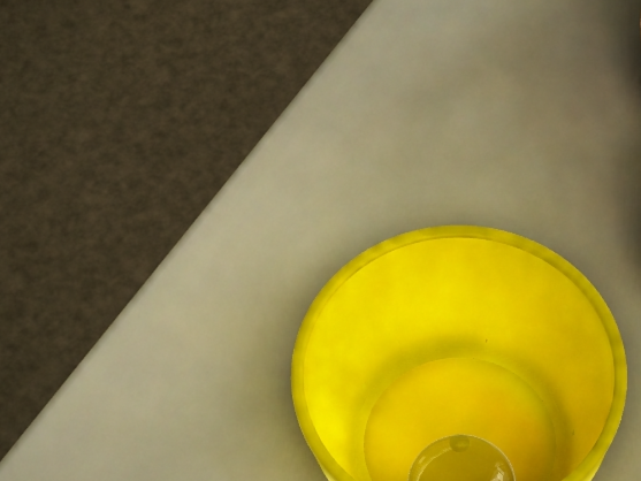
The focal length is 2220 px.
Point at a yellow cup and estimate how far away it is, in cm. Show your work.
Position in the image: (532, 348)
Edge pixels: (308, 310), (602, 458)
Size in pixels = sqrt((602 - 308)^2 + (458 - 310)^2) = 329 px
True size: about 5.9 cm
Depth = focal length * true size / size in pixels = 2220 * 5.9 / 329 = 39.8 cm
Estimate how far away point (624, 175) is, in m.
0.445
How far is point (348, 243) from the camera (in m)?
0.442
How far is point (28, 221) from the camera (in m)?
1.450
